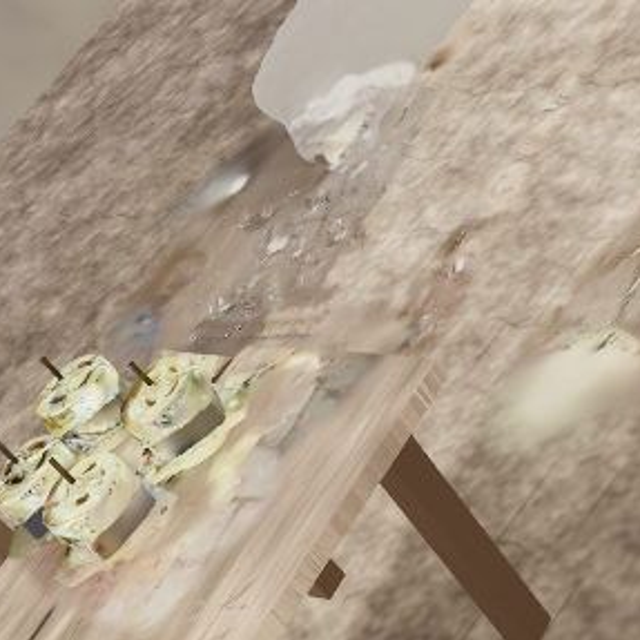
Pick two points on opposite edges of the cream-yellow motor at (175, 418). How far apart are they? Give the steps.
True size ≈ 15.2 cm
Endpoints: (124, 424), (247, 410)
Size in pixels = sqrt((247 - 124)^2 + (424 - 410)^2) = 124 px
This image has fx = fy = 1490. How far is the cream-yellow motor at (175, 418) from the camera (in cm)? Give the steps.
Depth = focal length * true size / size in pixels = 1490 * 15.2 / 124 = 182.6 cm
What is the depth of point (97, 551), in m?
1.766
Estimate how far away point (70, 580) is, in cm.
179.5
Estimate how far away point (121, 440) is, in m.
2.001
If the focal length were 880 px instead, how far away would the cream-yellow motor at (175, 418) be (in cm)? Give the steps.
Depth = focal length * true size / size in pixels = 880 * 15.2 / 124 = 107.9 cm
